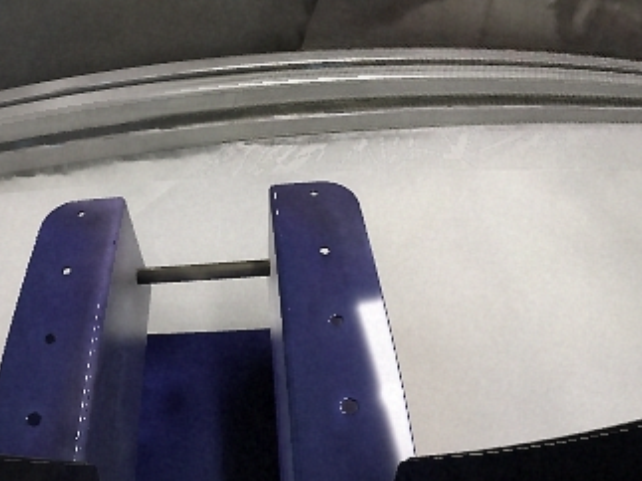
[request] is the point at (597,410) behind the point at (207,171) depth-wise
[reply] no
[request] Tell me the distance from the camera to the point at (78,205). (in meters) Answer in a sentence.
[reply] I'd say 0.135 m.
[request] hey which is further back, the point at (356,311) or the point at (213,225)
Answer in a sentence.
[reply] The point at (213,225) is the more distant one.
